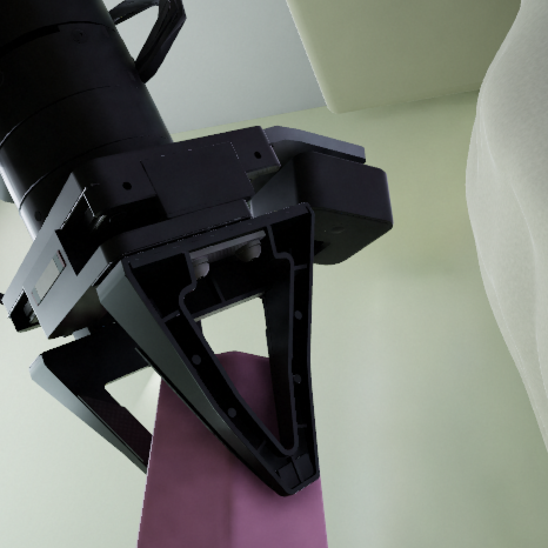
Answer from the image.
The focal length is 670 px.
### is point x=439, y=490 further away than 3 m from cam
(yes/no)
No.

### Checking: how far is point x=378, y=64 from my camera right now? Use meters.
The camera is 1.98 m from point x=378, y=64.

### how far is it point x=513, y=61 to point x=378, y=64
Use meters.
Roughly 0.79 m.

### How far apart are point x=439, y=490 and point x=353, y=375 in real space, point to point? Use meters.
That's roughly 0.38 m.

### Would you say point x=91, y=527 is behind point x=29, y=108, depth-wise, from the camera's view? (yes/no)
Yes.

